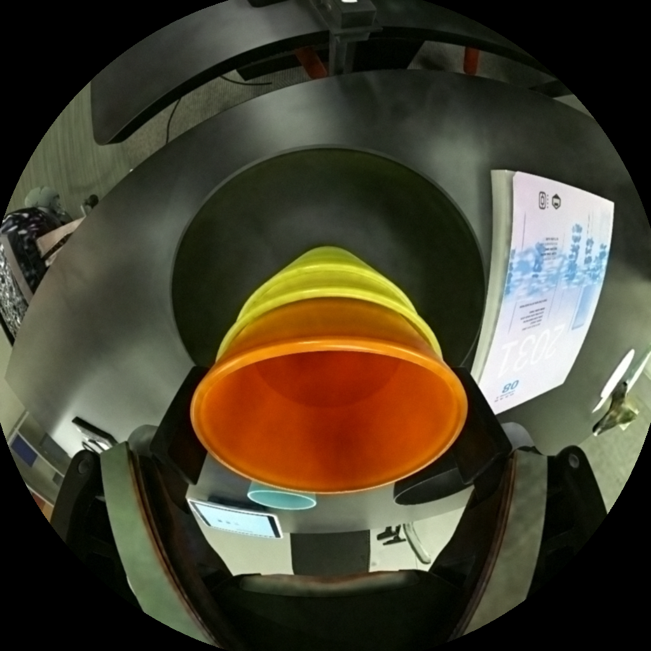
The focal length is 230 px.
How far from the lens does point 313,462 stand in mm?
87

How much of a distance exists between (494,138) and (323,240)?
158 millimetres

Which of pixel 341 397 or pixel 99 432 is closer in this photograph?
pixel 341 397

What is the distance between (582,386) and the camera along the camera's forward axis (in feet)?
0.87

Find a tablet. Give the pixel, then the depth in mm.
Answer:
(219,510), 448 mm

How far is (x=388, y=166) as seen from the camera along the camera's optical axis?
0.08 m

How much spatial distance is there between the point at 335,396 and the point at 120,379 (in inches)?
12.43

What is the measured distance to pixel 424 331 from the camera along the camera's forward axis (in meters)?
0.06

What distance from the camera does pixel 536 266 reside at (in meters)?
0.13

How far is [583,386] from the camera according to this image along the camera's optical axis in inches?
10.45

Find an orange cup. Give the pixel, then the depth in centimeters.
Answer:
[313,411], 10.7 centimeters

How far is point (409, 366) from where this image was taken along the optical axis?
0.282 feet

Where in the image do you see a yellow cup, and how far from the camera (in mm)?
(340, 260), 79 mm

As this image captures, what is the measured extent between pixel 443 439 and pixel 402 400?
0.091 ft

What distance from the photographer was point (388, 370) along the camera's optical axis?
0.339 feet

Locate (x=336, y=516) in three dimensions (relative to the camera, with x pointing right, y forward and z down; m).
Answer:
(0.033, 0.532, 0.567)

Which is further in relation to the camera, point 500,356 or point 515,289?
point 500,356

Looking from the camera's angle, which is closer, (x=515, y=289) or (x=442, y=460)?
(x=515, y=289)

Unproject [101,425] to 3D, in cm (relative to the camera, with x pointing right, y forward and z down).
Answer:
(-51.8, 32.6, 23.1)

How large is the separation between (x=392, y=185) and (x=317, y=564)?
159.6 cm
